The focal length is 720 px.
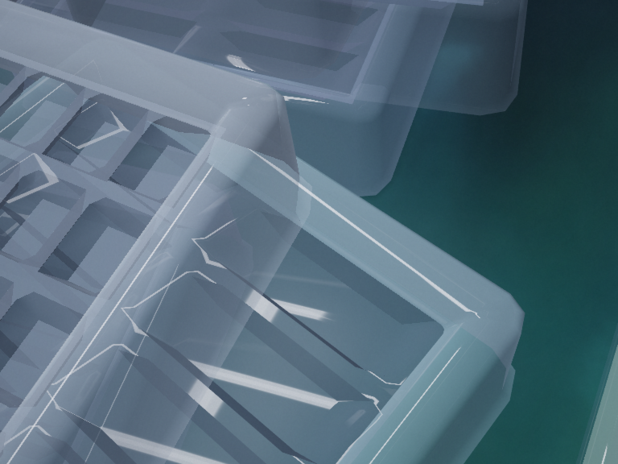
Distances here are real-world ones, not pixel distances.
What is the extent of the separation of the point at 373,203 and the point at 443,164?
0.039m

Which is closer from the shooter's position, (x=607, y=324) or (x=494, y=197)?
(x=607, y=324)

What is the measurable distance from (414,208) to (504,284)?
53 millimetres

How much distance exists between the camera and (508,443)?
0.877ft

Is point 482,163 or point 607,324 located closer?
point 607,324

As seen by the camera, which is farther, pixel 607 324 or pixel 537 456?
pixel 607 324

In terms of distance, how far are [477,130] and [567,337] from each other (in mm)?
110

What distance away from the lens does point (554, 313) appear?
29.4cm

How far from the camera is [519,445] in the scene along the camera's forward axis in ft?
0.875

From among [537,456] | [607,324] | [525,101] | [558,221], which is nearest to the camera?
[537,456]

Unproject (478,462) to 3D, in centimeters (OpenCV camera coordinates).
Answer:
(6.2, 8.4, 26.4)

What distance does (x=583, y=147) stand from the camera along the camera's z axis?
0.337m

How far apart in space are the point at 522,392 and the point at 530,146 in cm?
12.2

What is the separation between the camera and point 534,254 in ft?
1.013

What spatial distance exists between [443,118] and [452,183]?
3.9 centimetres

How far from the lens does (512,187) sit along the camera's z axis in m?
0.328

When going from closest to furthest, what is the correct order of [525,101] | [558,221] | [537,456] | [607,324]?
1. [537,456]
2. [607,324]
3. [558,221]
4. [525,101]

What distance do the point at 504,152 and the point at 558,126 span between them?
0.031 meters

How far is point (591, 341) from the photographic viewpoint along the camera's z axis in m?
0.286

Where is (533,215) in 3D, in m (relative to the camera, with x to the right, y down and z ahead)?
(0.099, -0.007, 0.319)

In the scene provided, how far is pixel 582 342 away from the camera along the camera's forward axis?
0.939 ft

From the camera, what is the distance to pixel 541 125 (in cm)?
34.6

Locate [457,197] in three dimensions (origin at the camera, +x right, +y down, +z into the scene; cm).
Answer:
(6.7, -1.5, 32.7)
